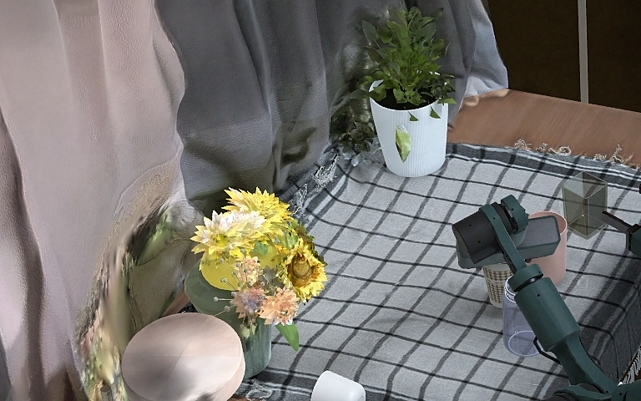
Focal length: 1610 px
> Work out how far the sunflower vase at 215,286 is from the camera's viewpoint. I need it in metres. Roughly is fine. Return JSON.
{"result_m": 2.5}
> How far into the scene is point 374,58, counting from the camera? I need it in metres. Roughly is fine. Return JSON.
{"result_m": 2.9}
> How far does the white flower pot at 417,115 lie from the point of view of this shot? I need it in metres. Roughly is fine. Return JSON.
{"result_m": 2.9}
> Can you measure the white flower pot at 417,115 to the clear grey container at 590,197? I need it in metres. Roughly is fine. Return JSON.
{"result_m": 0.4}
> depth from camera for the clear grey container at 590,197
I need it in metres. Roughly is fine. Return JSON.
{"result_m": 2.7}
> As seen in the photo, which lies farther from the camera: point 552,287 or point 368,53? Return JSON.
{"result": "point 368,53"}
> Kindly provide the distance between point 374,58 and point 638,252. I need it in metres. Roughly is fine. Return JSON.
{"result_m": 0.6}
